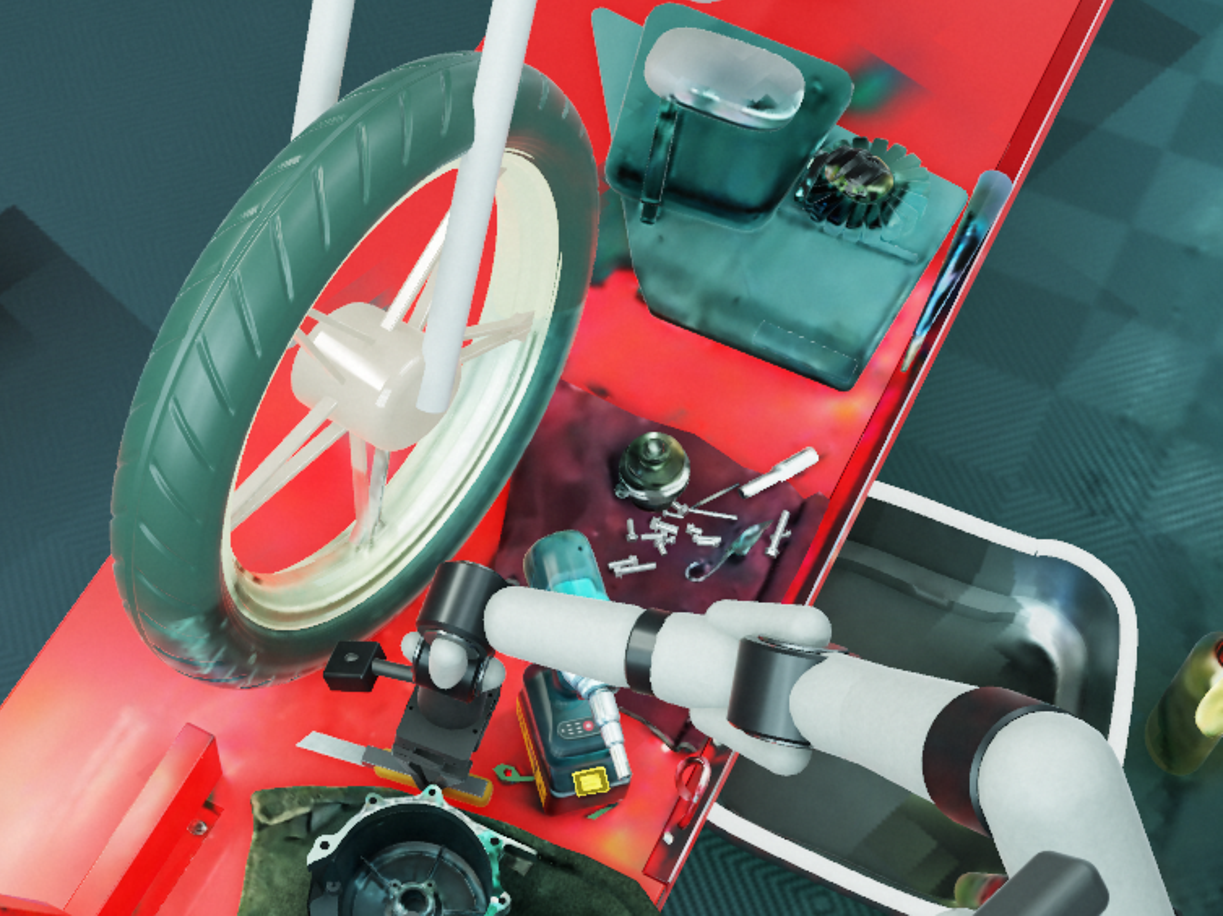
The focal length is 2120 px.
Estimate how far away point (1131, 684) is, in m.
2.481
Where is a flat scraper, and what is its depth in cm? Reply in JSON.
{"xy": [359, 757], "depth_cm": 187.8}
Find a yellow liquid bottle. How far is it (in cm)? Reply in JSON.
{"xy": [1178, 725], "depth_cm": 249.2}
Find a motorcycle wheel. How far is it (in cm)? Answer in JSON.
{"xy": [298, 226], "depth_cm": 151.7}
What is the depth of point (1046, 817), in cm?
120.1
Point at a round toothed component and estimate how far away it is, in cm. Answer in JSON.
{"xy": [861, 181], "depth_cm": 219.0}
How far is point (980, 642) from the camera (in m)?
2.662
